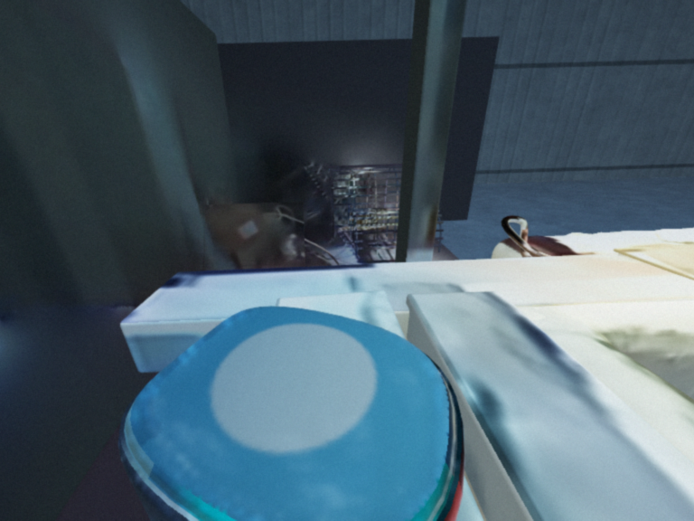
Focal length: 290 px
How far would I have to move to get from the surface at column 186, row 492 to the surface at column 293, row 333 in a straight line (centimetres)? Number only.
Answer:
4.6
Could you check if the surface at column 152, row 382 is closer to the camera than 20 centimeters?
Answer:
Yep
distance the surface at column 152, row 382 and the surface at column 316, row 338
Measure in centimetres. Number only.
Answer:
4.7
